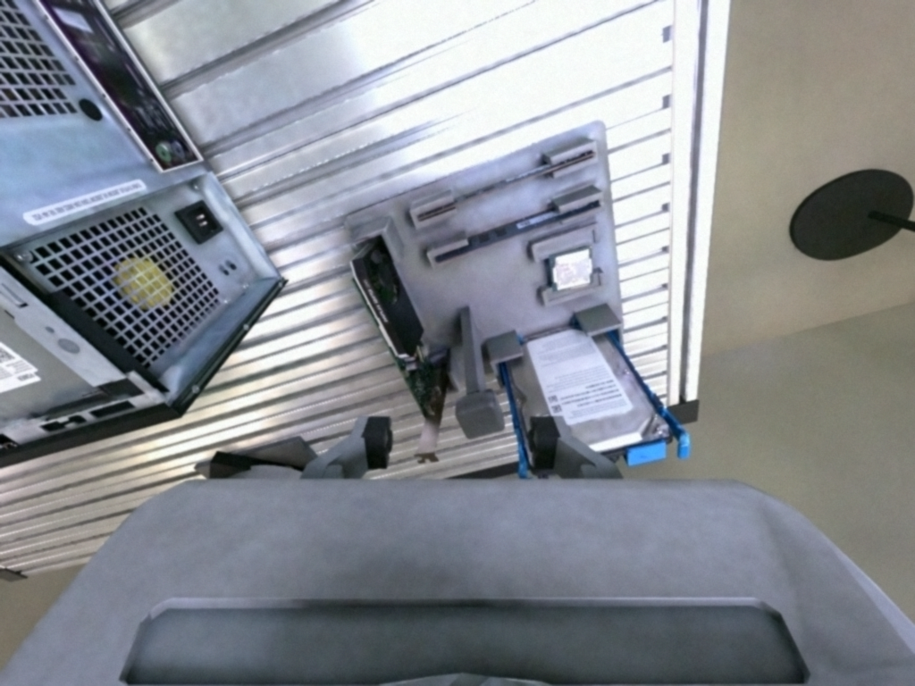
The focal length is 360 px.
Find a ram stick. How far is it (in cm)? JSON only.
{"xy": [473, 195], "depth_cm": 27.0}
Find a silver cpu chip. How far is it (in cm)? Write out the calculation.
Pixel: (580, 268)
Endpoints: (550, 273), (592, 263)
Span in pixels = √((592 − 550)² + (273 − 263)²) = 43 px
Physical span ≈ 3.7 cm
Depth = focal length × physical span / span in pixels = 360 × 3.7 / 43 = 31.0 cm
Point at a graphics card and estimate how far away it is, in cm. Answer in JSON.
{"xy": [373, 266], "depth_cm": 26.7}
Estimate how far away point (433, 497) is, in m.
0.110
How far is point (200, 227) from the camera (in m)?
0.267
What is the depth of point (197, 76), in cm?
25.6
